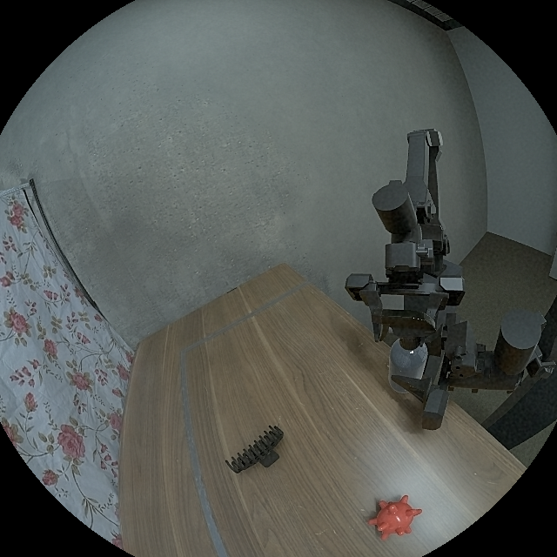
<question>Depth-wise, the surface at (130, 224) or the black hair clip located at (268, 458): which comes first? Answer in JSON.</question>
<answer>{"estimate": "black hair clip located at (268, 458)"}</answer>
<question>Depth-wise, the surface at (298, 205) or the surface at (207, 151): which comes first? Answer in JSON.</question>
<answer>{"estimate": "surface at (207, 151)"}</answer>
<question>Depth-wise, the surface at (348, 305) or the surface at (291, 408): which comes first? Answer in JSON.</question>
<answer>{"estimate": "surface at (291, 408)"}</answer>
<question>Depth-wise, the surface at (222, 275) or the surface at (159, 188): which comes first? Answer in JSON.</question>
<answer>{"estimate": "surface at (159, 188)"}</answer>
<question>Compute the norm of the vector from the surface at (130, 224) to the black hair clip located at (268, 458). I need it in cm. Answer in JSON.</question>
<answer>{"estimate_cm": 80.6}</answer>
